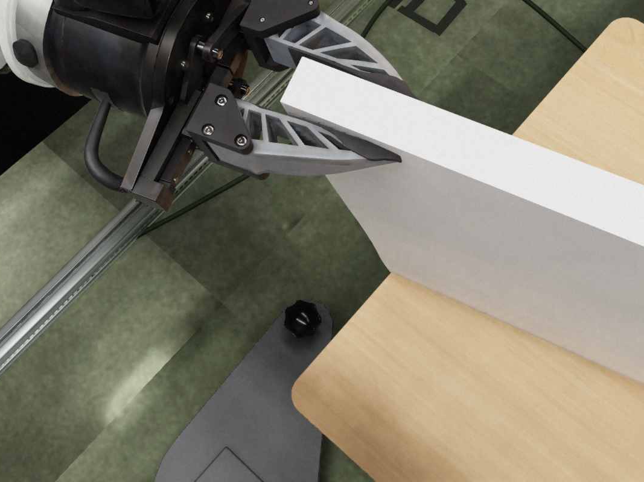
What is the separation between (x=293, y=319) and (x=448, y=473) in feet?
1.928

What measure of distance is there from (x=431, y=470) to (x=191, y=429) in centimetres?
65.9

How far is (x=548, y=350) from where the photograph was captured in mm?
775

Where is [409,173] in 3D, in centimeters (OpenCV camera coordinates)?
(4.1, -3.2, 36.0)

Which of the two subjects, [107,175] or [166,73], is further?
[107,175]

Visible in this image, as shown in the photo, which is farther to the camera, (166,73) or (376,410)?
(376,410)

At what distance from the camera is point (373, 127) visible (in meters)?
0.330

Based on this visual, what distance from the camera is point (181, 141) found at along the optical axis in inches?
14.01

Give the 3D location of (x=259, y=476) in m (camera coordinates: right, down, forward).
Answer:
(-0.104, 0.393, 1.266)

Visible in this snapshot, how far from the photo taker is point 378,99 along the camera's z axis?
13.06 inches

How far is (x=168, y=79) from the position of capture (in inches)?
13.30

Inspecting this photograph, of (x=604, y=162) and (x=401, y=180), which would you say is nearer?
(x=401, y=180)

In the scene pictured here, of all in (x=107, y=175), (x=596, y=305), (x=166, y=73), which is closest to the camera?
(x=166, y=73)

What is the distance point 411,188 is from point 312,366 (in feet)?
1.442

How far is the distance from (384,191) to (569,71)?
1.797 ft

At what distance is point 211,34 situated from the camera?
0.360 m

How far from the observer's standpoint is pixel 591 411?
74.9 centimetres

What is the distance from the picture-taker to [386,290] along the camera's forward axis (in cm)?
81.5

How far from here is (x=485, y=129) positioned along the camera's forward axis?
0.320m

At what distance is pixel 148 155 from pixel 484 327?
0.523 m

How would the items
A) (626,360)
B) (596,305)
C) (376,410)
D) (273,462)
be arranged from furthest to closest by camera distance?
(273,462)
(376,410)
(626,360)
(596,305)

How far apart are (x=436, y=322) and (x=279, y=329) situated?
1.952 feet

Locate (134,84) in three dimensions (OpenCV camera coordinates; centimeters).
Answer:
(-8.6, -7.2, 34.9)
